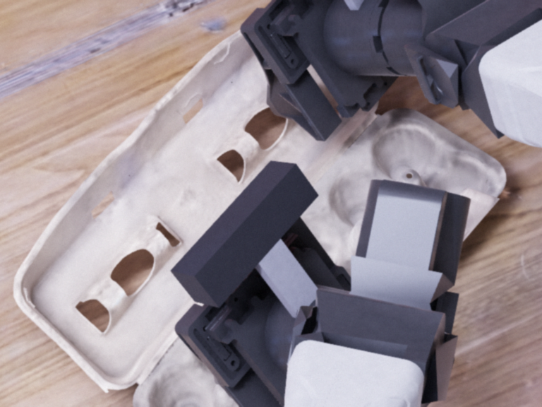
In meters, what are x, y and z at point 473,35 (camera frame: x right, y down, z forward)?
(0.115, -0.095, 0.949)

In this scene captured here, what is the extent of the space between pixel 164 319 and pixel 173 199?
8.5 cm

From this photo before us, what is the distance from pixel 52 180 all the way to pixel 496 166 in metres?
0.324

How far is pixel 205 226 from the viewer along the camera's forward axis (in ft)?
3.840

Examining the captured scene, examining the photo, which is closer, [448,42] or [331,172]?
[448,42]

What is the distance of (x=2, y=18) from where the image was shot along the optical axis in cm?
131.1

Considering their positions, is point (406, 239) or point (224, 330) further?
point (224, 330)

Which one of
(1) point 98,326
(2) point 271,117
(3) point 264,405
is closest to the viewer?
(3) point 264,405

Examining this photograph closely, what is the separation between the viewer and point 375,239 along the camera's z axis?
0.898m

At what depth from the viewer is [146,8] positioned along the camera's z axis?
1.305 meters

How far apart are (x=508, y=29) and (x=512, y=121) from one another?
0.055m

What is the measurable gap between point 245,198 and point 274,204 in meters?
0.018

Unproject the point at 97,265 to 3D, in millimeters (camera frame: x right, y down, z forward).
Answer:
(-118, 42, 1143)

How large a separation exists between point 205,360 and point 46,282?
189mm

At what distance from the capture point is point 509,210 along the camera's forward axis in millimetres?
1185

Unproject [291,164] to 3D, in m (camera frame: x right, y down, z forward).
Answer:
(0.011, -0.022, 0.949)

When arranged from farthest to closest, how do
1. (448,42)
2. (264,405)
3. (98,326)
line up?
(98,326) → (264,405) → (448,42)

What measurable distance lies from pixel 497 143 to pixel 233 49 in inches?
7.98

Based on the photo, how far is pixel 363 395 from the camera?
788mm

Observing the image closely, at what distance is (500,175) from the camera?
116.0 centimetres

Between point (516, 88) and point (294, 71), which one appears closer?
point (516, 88)

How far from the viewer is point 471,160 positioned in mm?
1173

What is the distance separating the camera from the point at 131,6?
130.7 centimetres
